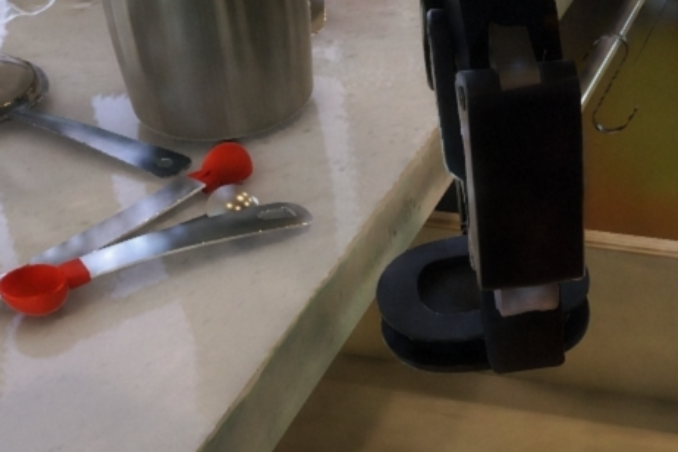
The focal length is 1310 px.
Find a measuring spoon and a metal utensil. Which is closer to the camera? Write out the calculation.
Measuring spoon: pixel (37, 288), depth ≈ 45.9 cm
Metal utensil: pixel (22, 90), depth ≈ 58.0 cm
Comparison: 45.9 < 58.0
Answer: measuring spoon
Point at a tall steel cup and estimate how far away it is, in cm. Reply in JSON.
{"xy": [220, 19], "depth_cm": 52.1}
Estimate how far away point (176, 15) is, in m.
0.517
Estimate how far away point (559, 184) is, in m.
0.306
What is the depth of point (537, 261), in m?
0.319
